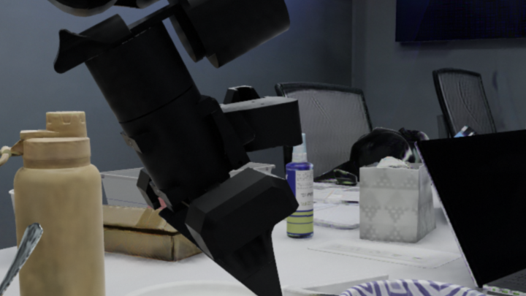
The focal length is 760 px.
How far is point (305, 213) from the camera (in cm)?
140.5
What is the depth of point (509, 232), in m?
1.161
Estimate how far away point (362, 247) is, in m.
1.338
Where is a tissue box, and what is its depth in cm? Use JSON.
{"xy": [402, 193], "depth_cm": 136.1}
